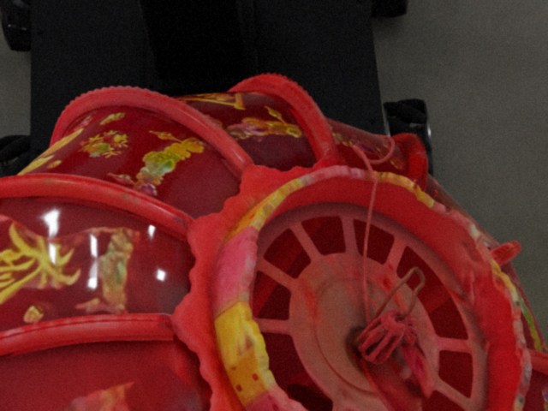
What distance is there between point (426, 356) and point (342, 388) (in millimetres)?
90

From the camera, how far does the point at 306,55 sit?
6.964 feet

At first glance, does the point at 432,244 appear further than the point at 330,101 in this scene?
No

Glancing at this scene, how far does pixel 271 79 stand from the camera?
3.953 feet

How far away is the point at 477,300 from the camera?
1.092m

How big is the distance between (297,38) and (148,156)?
3.668 ft

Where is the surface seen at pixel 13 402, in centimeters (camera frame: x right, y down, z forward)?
(-18.3, 13.9, 94.5)

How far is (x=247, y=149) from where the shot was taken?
1.086 metres

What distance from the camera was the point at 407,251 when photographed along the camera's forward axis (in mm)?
1363

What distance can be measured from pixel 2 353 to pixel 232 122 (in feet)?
0.935

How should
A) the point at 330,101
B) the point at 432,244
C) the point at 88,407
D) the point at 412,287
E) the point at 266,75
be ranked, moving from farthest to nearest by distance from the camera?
the point at 330,101, the point at 412,287, the point at 266,75, the point at 432,244, the point at 88,407

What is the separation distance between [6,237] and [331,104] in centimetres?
111.3

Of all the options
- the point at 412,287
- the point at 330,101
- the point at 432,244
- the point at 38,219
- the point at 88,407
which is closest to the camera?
the point at 88,407

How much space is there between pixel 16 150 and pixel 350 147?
1161mm

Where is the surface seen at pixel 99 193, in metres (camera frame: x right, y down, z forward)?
(-0.130, -0.009, 1.002)

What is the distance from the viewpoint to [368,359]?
1007mm

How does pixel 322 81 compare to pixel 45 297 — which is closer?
pixel 45 297

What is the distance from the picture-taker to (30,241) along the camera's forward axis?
3.338ft

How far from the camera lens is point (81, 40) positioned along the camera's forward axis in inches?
85.00

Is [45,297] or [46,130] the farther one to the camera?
[46,130]

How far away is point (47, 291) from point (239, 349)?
160mm

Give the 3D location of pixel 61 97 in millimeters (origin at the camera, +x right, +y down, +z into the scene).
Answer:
(-335, -170, 2116)

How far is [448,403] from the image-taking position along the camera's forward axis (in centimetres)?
135.6
